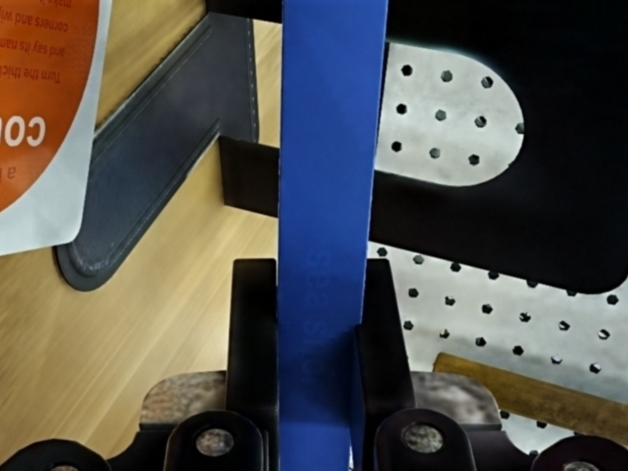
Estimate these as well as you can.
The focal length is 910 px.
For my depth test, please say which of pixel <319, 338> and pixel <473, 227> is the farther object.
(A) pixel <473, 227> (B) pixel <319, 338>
(A)

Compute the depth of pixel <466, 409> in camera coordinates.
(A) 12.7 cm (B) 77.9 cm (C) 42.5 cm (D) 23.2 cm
(A)

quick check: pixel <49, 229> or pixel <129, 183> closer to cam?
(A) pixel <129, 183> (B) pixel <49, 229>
(B)

